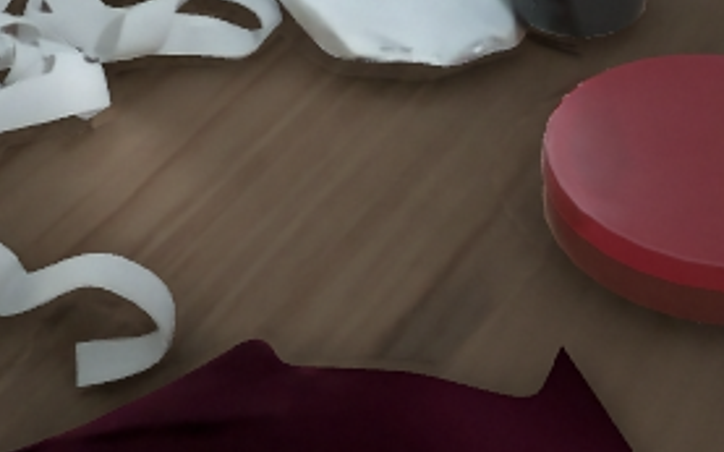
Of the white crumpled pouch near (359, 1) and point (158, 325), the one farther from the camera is the white crumpled pouch near (359, 1).
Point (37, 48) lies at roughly 49.4 cm from the camera.
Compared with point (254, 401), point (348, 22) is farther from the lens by 12.3 cm.
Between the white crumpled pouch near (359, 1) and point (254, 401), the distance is 19.5 cm.
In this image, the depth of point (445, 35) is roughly 49.6 cm.
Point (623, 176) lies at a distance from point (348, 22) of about 13.6 cm.
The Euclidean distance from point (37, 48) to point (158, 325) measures 15.4 cm.
